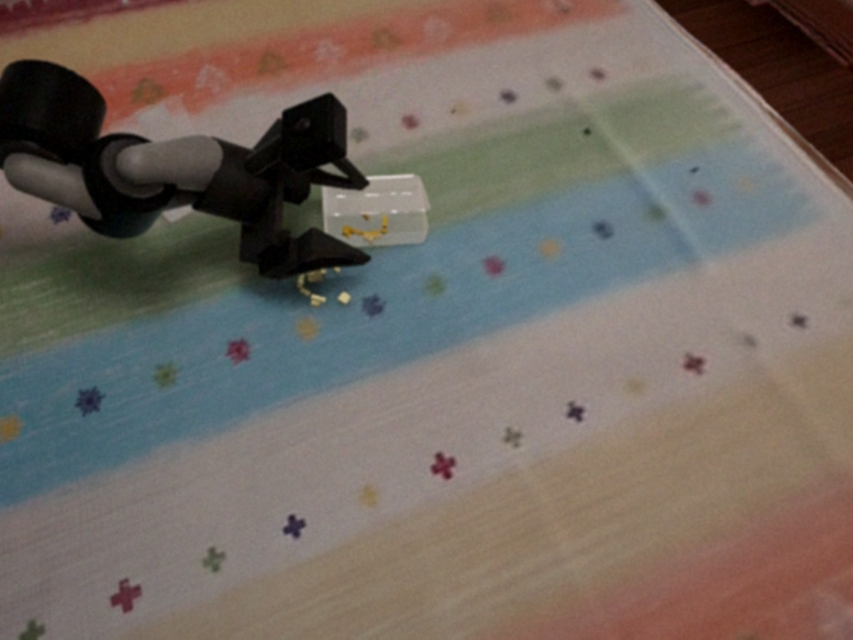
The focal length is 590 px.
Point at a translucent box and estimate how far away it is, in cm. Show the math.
Position in the image: (411, 220)
Endpoints: (324, 214), (430, 207)
Span in pixels = sqrt((430 - 324)^2 + (214 - 207)^2) = 106 px
True span: about 9.3 cm
Depth = focal length * true span / span in pixels = 590 * 9.3 / 106 = 51.8 cm
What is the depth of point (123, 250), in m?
0.537
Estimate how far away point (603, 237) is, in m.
0.563
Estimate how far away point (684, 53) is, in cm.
70.6
